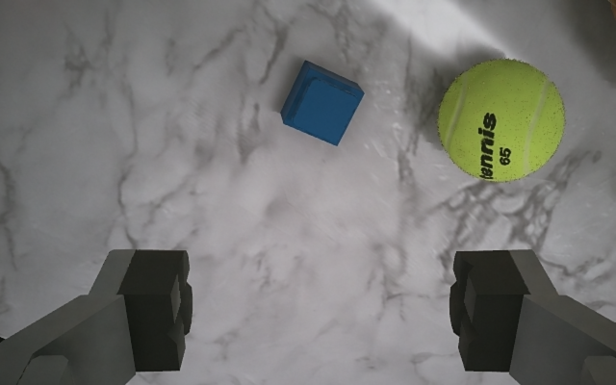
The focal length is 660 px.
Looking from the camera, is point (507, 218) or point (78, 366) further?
point (507, 218)

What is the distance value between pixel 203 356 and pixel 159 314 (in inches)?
12.24

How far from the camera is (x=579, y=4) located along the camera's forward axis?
35.3 cm

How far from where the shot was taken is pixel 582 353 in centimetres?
10.6

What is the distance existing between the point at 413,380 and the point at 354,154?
17.0 cm

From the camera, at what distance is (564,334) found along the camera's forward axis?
0.355ft

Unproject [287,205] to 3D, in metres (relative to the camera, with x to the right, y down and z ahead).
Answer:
(-0.012, 0.007, 0.380)

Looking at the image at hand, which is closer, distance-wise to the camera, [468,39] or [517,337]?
[517,337]

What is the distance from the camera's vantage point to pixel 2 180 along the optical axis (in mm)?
353

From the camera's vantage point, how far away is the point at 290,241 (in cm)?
38.9

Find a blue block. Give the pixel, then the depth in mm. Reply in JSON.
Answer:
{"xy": [313, 101], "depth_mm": 332}

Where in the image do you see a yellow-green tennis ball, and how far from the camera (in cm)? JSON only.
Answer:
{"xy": [490, 135], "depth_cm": 31.4}

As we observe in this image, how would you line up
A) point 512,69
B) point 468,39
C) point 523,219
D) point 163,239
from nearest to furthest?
1. point 512,69
2. point 468,39
3. point 163,239
4. point 523,219

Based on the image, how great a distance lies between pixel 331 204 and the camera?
383mm

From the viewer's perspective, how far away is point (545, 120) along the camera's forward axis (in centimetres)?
31.3

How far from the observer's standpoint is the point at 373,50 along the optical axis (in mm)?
349

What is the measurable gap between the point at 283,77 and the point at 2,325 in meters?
0.220

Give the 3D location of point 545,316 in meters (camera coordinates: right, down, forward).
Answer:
(0.040, 0.021, 0.111)

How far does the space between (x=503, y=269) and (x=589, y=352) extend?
0.073ft
